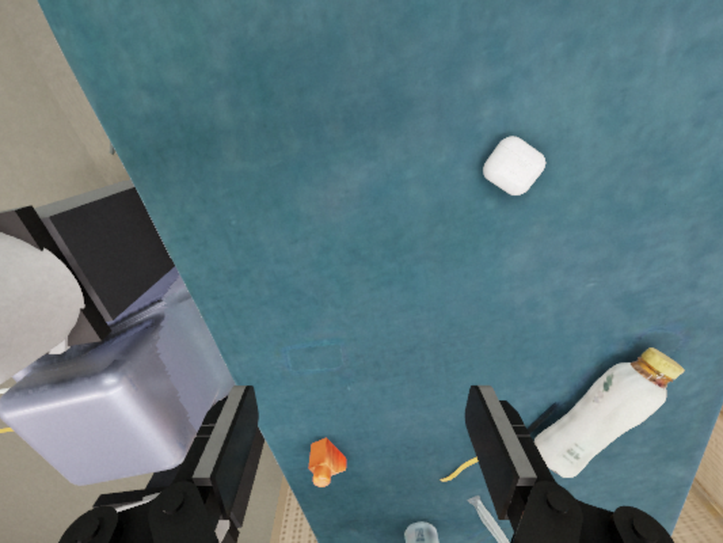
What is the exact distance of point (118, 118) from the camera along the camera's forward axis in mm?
307

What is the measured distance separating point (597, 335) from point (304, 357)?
0.396m

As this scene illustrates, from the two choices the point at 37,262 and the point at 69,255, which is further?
the point at 69,255

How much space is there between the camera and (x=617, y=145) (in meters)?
0.331

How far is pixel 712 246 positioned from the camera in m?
0.384

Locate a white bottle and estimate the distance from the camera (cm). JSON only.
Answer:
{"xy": [605, 402], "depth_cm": 43.4}

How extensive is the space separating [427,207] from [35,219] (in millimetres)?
426

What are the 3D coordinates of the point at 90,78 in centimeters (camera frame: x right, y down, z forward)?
(-24.8, -17.7, 29.1)

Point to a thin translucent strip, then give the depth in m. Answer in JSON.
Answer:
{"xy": [494, 527], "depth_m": 0.623}

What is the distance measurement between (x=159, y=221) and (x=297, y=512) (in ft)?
4.391

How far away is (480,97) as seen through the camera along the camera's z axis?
1.011 feet

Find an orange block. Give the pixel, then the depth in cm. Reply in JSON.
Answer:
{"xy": [324, 450], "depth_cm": 49.7}

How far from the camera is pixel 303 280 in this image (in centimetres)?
39.0

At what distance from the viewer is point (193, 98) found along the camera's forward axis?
30.1 centimetres

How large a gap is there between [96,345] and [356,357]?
41.2 cm

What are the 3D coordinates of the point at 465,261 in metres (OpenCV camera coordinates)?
(0.124, -0.012, 0.384)

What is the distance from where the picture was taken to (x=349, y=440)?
0.521m

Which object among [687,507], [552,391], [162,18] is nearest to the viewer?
[162,18]

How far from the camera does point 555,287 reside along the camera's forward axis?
403 mm

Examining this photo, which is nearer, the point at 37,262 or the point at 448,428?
the point at 37,262
